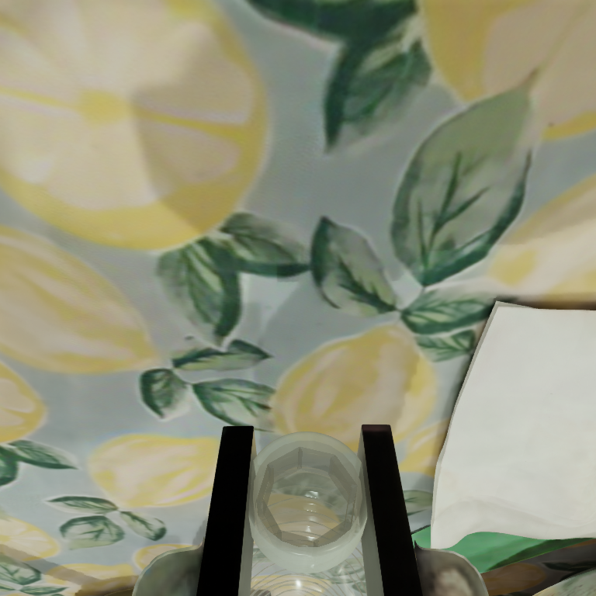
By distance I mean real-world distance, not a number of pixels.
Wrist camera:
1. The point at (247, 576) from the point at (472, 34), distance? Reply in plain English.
About 12.7 cm apart.
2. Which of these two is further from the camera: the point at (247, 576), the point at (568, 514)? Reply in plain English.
The point at (568, 514) is farther.
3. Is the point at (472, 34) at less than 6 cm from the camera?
no
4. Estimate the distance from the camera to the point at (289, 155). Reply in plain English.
The point at (289, 155) sits about 12.1 cm away.
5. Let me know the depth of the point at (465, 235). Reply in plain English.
It's roughly 13.9 cm from the lens.
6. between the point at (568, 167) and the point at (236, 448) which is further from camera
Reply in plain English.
That's the point at (568, 167).
